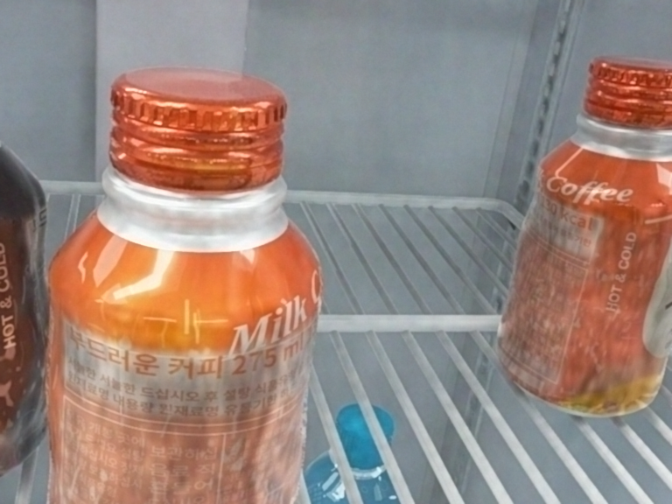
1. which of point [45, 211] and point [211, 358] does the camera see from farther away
point [45, 211]
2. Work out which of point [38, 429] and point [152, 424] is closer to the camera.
point [152, 424]
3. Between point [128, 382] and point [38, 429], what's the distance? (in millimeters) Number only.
95
